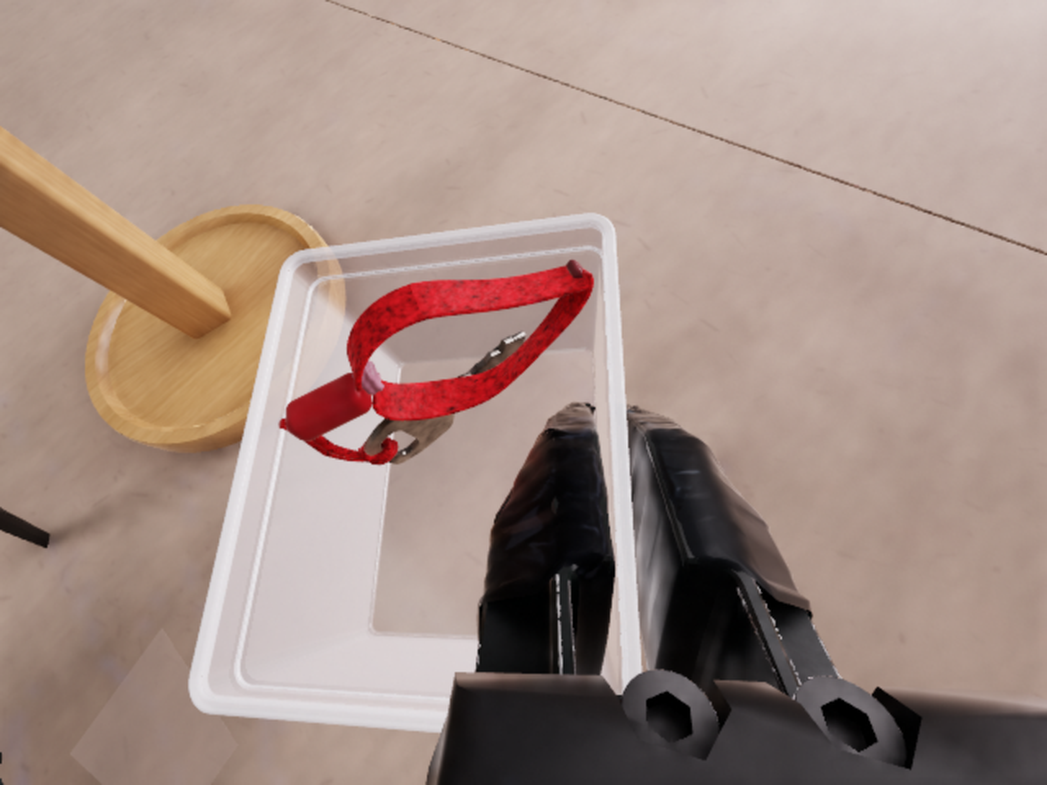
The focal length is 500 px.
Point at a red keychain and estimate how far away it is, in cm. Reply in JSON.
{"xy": [313, 411], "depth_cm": 9.9}
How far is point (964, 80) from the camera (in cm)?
21.6
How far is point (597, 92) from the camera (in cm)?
25.4
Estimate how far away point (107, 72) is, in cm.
34.6
